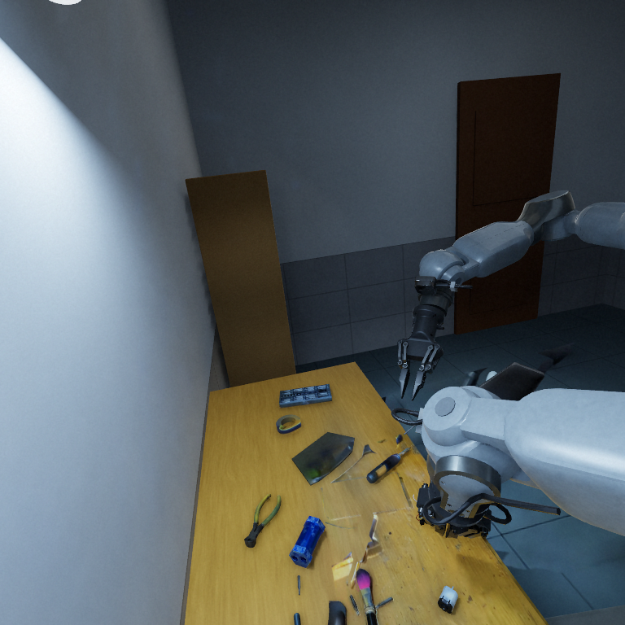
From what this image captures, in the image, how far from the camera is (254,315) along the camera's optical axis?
155.0 cm

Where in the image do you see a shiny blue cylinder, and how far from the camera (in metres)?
[308, 545], 0.595 metres

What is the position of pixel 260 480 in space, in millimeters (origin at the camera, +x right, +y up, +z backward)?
(-112, -359, -780)

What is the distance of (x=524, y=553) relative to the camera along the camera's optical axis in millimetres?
1430

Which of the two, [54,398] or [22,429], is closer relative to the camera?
[22,429]

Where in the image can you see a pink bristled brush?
(365, 592)

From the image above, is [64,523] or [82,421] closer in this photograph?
[64,523]

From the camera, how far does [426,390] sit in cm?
256.3

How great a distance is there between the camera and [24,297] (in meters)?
0.297

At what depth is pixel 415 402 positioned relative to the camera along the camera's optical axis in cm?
244.4

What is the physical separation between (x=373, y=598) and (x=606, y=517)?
0.415m

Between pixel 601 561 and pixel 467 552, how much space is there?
127.7cm

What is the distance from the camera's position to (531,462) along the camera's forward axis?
267 mm

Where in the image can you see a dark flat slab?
(326,448)

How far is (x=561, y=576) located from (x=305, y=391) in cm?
121.9

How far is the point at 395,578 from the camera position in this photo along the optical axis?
560mm

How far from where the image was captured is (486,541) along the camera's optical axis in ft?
2.037

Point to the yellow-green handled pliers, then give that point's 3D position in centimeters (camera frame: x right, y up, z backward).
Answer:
(251,539), at (-10.7, -39.5, -63.4)

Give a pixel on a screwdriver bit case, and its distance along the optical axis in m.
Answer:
(302, 395), 1.047 m

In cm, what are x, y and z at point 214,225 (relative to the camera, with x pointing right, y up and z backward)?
(-37.8, 33.4, -140.7)

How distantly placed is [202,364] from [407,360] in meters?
0.639

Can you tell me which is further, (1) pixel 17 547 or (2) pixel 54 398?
(2) pixel 54 398
